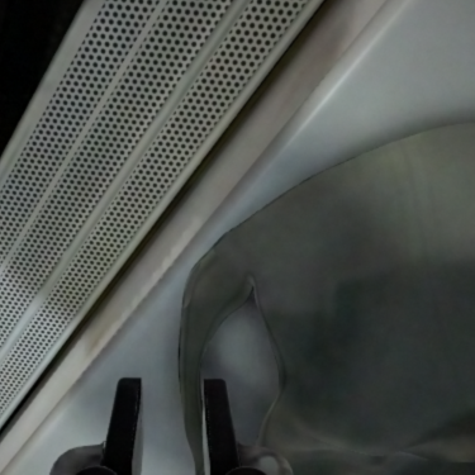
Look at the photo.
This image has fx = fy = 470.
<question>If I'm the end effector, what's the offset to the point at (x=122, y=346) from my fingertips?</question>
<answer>0.02m to the left, then 0.00m up, then 0.04m forward.</answer>
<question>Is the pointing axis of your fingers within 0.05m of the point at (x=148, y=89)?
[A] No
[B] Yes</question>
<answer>A</answer>
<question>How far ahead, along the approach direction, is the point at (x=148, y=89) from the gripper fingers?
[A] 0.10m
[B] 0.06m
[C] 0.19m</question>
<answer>C</answer>
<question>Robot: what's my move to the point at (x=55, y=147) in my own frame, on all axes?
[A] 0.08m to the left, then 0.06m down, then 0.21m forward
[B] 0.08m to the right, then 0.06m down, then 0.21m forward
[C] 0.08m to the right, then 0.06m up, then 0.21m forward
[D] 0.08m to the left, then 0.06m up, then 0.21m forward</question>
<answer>D</answer>
